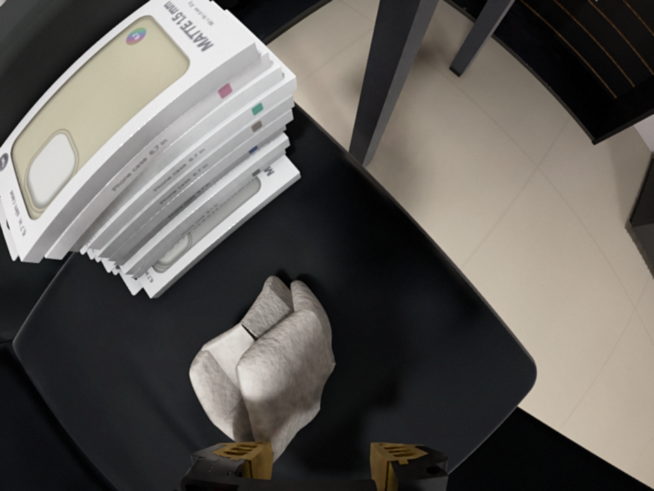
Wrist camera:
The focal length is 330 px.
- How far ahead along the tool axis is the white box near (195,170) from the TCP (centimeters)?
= 1.1
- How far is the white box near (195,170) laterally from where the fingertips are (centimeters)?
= left by 8.1
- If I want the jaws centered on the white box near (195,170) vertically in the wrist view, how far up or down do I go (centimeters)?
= up by 17.5
